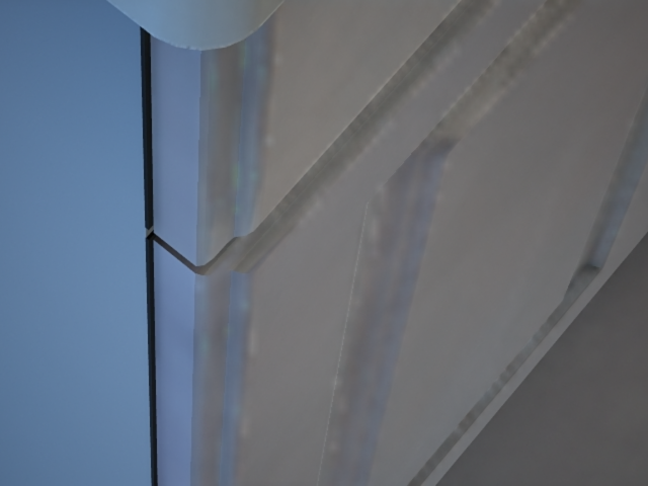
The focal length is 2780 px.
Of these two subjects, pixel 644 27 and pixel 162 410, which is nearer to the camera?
pixel 162 410

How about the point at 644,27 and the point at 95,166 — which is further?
the point at 644,27

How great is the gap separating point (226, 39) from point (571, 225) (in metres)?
0.576

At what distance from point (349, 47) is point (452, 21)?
0.085 meters

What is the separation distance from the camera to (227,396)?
0.700m

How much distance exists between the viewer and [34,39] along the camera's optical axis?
1.816ft

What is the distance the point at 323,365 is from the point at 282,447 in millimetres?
43

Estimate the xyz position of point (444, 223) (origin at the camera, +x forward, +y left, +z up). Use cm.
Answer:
(78.5, -3.4, 0.6)

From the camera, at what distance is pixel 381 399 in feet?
2.987

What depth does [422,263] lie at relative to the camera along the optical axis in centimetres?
79.9

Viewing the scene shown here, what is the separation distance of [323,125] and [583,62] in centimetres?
23.5

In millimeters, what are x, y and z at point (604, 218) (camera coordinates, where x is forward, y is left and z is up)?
(1130, -114, 10)

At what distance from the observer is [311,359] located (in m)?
0.750

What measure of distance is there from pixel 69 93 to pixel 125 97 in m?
0.026

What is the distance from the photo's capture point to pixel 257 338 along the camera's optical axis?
26.42 inches

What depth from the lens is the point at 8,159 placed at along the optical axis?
63.3cm

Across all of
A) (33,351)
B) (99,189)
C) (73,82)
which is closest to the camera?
(73,82)

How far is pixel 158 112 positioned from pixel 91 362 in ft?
0.646

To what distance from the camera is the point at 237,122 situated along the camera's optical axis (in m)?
0.537

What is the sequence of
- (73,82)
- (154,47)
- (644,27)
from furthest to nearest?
(644,27) → (73,82) → (154,47)

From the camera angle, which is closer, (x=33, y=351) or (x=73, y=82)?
(x=73, y=82)

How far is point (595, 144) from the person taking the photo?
931 mm

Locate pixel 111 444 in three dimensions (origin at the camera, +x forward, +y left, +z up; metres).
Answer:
(0.785, 0.060, -0.057)
